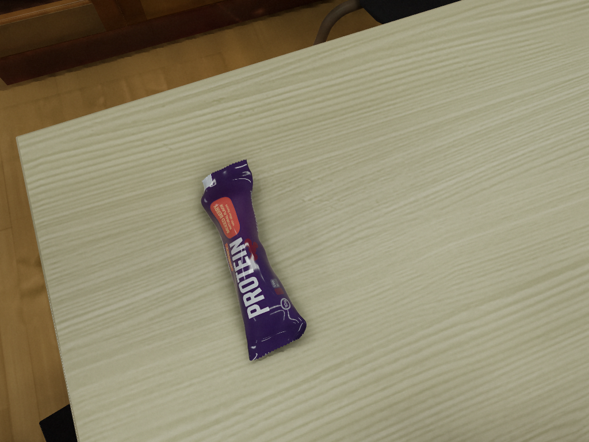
Prompt: What depth does the camera see the purple protein bar near (x=248, y=275) at? Give it in mm. Digits only.
Response: 316

Prompt: how far is the spot at (x=23, y=262) from the purple protein bar near (x=248, y=275) in real life
Give it in mm. Digits only.
Response: 972

Prompt: Please estimate how far the spot at (x=213, y=265) lies from the spot at (x=298, y=134). Give it in mm. Digits only.
Response: 137

Prompt: Report the depth value at the spot at (x=298, y=134). Give it in mm. Digits only.
Response: 393

Prompt: I'd like the distance from the camera to the spot at (x=23, y=262). Give it in mm. Digits only.
Response: 1067

Prompt: What is the distance between the camera and the spot at (x=508, y=233)? Give it in mm. Digits only.
Response: 363

Prompt: Depth-wise, the spot at (x=38, y=170) or the spot at (x=150, y=383): which comes first?
Response: spot at (x=150, y=383)

Prompt: Give me the depth of the spot at (x=98, y=177). Give it in mm. Digits only.
Response: 373

